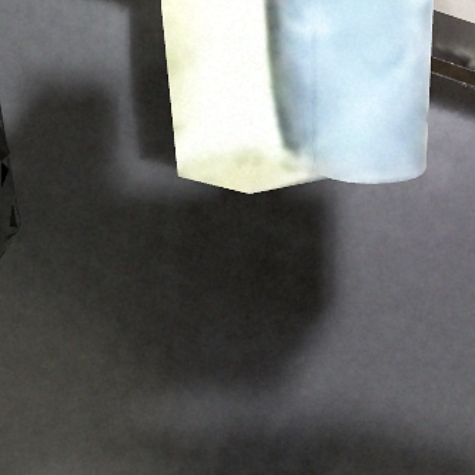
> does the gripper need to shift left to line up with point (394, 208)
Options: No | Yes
No
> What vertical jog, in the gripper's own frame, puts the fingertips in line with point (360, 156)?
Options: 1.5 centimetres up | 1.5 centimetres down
1.5 centimetres down
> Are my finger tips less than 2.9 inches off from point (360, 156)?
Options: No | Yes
Yes
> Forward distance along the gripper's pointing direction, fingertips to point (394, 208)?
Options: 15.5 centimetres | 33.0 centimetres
15.5 centimetres
